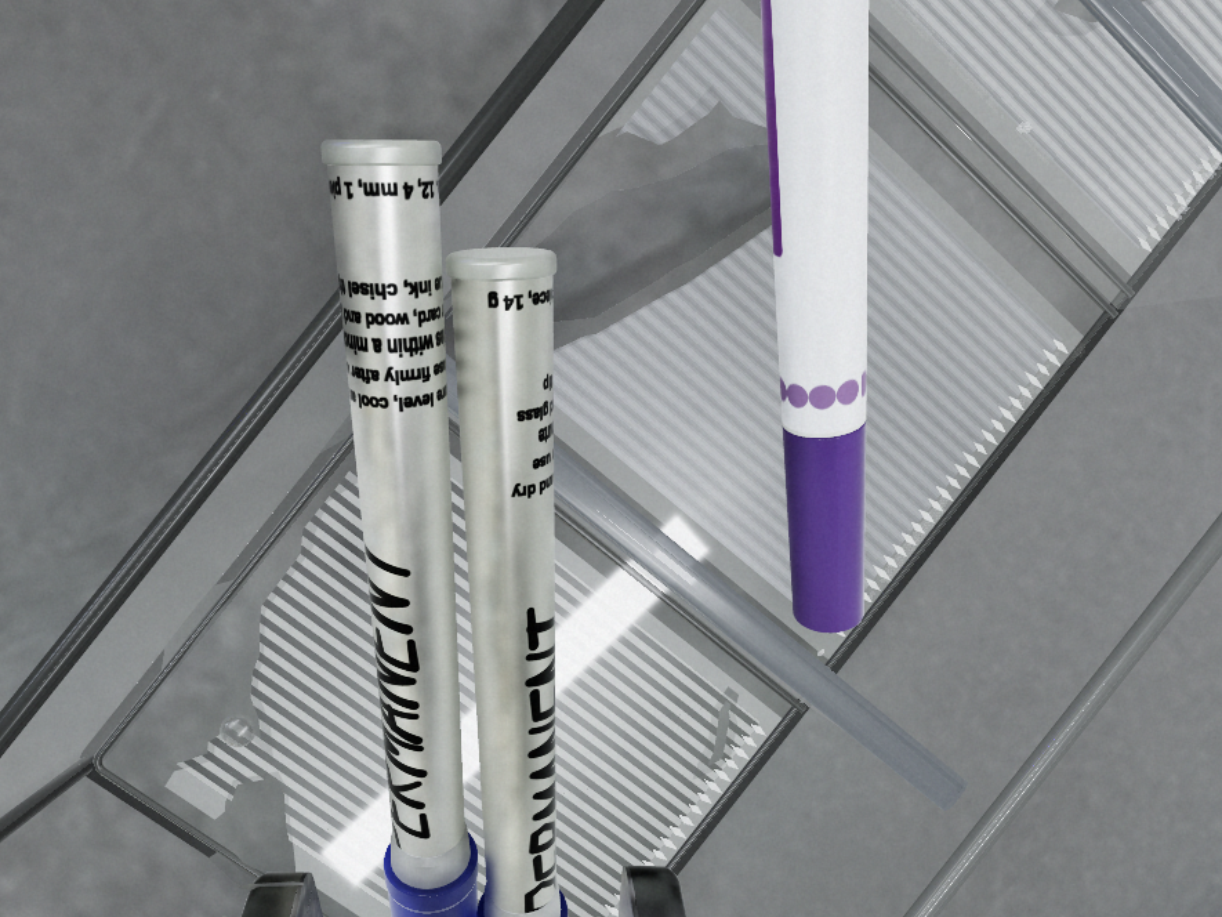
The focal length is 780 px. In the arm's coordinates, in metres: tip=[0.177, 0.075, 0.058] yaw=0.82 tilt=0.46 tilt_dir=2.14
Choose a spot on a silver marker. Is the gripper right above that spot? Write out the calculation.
Silver marker: pixel (406, 477)
Spot straight below the gripper: (462, 805)
Error right in the image ≈ -0.008 m
Error up in the image ≈ 0.058 m
Image right, in the arm's axes = (cos(yaw), sin(yaw)) = (cos(0.82), sin(0.82)) = (0.682, 0.731)
Image up, in the arm's axes = (-sin(yaw), cos(yaw)) = (-0.731, 0.682)
Move = error right · image right + error up · image up = -0.008 · (0.682, 0.731) + 0.058 · (-0.731, 0.682) = (-0.048, 0.034) m
New position = tip + move = (0.177, 0.075) + (-0.048, 0.034) = (0.129, 0.109) m
Distance to move = √((-0.048)² + 0.034²) = 0.059 m
Lined up (within 0.02 m)? 0.059 ≥ 0.02, so no
